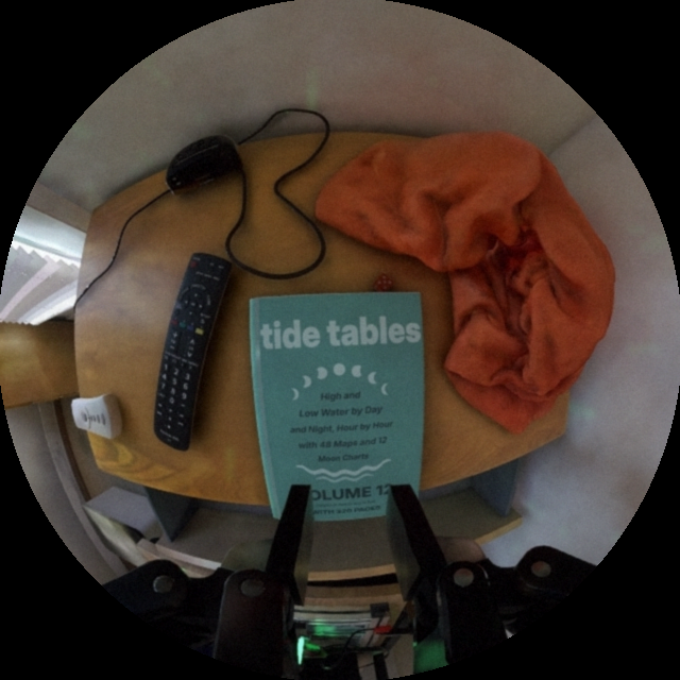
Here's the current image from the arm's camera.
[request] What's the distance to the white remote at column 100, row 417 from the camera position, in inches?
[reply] 7.2 in
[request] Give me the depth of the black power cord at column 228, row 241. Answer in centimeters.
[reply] 20.5 cm
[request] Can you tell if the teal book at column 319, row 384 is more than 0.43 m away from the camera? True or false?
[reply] false
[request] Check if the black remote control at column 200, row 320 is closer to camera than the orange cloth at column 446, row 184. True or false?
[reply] false
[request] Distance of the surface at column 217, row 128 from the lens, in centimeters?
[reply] 20.4 cm
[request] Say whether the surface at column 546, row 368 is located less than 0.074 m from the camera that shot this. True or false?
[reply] false
